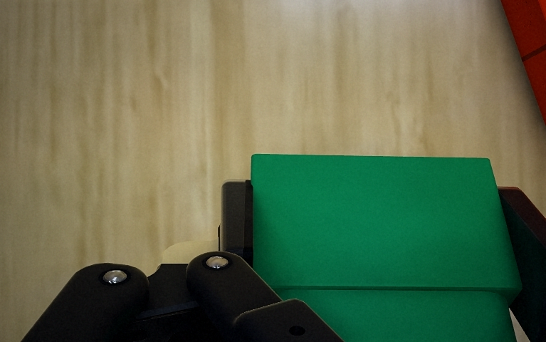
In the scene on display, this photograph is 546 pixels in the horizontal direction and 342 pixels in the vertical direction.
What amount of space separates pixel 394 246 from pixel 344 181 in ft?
0.071

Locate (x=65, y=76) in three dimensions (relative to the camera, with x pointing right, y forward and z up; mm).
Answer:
(-83, 257, 38)

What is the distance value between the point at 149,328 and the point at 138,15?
0.569 ft

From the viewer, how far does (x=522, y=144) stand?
0.262m

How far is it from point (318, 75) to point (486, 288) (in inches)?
5.33

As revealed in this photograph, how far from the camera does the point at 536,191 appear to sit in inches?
10.29

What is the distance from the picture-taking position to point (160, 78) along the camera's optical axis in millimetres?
258

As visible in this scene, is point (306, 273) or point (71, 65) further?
point (71, 65)

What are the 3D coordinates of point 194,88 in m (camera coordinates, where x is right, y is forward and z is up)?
(-0.032, 0.259, 0.033)

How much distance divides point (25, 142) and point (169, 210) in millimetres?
63

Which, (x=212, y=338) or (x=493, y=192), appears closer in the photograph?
(x=212, y=338)

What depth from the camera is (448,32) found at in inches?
10.38

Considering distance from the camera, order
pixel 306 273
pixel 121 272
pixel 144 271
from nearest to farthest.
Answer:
1. pixel 121 272
2. pixel 306 273
3. pixel 144 271

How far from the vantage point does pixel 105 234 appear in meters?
0.254

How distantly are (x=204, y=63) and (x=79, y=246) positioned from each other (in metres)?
0.088

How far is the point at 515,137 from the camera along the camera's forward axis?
262 millimetres

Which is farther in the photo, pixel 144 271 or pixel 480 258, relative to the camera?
pixel 144 271

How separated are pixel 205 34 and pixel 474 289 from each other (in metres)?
0.158

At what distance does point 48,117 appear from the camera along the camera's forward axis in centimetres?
25.6

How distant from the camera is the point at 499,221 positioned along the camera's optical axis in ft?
0.514

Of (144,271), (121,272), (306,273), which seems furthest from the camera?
(144,271)

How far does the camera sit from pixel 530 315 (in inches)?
5.57

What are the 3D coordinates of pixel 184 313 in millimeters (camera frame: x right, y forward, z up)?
(-16, 117, -26)
